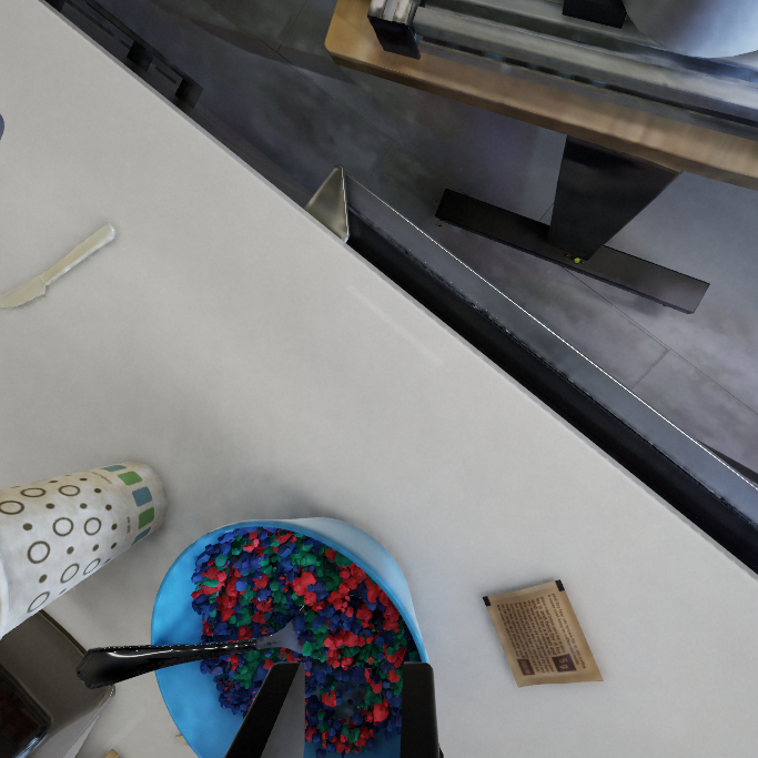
How wide is the brown packet located at (548, 639), for grasping purposes? [meters]
Answer: 0.051 m
So how far away from us is the patterned paper cup located at (37, 521) in this picture? [meters]
Answer: 0.225 m
